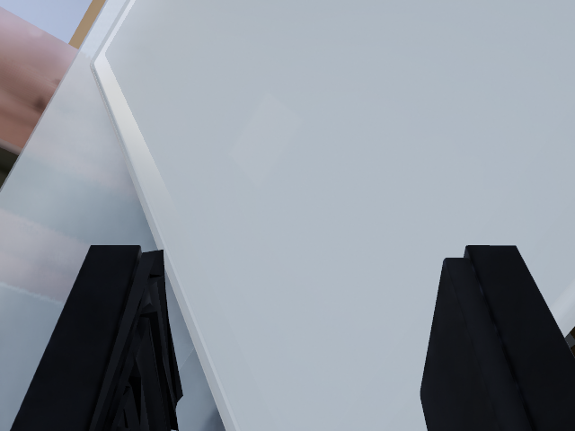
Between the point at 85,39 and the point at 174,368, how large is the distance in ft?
1.59

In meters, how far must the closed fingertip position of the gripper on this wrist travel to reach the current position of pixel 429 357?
0.02

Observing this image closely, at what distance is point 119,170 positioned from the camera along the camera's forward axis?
0.35 meters

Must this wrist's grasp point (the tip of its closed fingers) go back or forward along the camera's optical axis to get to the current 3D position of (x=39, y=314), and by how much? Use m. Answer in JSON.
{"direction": "forward", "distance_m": 0.263}

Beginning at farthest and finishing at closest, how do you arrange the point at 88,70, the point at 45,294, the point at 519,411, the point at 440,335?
the point at 88,70 > the point at 45,294 > the point at 440,335 > the point at 519,411

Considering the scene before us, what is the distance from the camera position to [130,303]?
7.7 cm

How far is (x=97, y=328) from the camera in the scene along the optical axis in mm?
73

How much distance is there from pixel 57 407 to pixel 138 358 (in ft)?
0.04

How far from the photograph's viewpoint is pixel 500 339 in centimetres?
7.3

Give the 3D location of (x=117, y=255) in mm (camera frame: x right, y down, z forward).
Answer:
(-22, 5, 84)

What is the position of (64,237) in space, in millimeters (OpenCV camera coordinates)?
(-126, 12, 374)

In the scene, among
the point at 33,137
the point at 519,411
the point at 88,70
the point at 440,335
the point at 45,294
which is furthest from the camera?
the point at 33,137

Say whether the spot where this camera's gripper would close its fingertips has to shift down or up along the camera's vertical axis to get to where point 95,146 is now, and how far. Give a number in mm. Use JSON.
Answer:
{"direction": "up", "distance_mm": 57}

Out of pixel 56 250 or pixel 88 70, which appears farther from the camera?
pixel 88 70

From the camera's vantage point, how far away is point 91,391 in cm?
6.6

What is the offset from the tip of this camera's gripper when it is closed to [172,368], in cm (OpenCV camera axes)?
(-1.8, 0.6, 0.0)

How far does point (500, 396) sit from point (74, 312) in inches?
1.85

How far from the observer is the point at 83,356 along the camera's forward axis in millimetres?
70

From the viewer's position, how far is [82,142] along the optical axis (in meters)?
0.42

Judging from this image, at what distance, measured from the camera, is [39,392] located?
0.07m

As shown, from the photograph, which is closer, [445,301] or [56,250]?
[445,301]

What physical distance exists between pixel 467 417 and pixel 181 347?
0.17 meters

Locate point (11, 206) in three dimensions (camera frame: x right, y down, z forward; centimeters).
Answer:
(-21.0, -0.7, 50.5)

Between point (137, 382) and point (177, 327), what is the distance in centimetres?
16.8

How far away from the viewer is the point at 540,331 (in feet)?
0.24

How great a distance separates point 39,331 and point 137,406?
0.30 m

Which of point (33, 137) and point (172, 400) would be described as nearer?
point (172, 400)
